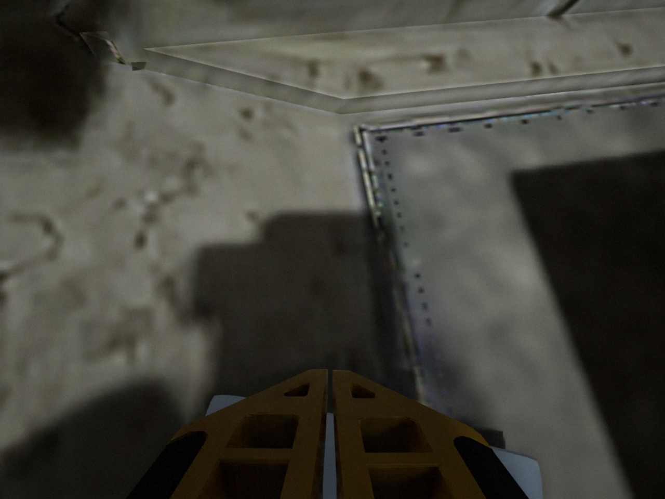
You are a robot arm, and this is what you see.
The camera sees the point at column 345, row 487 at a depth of 47 millimeters.
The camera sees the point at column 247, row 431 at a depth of 64 millimeters.
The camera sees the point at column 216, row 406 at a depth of 84 millimeters.
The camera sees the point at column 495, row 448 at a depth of 80 millimeters.
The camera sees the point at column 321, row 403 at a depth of 68 millimeters.
